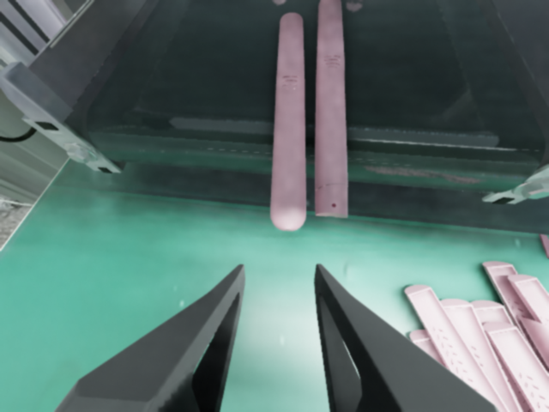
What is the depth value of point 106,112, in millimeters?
198 millimeters
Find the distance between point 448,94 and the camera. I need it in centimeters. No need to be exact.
19 centimeters
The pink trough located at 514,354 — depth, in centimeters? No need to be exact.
18 centimeters
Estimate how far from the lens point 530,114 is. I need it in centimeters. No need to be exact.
18 centimeters
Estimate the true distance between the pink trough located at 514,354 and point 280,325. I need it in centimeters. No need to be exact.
21 centimeters
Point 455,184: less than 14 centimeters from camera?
No
